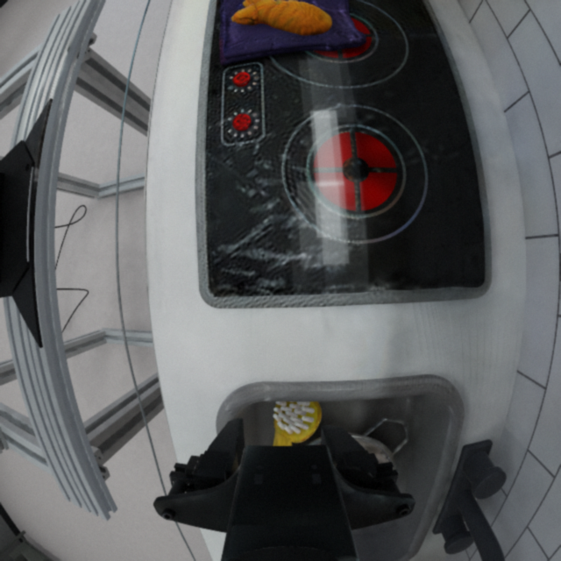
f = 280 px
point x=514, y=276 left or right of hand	right
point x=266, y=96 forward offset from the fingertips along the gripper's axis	0.024 metres
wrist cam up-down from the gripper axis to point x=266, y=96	up: 0.207 metres
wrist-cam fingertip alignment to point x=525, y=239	right: 0.171 metres and up: 0.115 metres
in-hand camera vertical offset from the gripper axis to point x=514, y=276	up: 0.089 metres
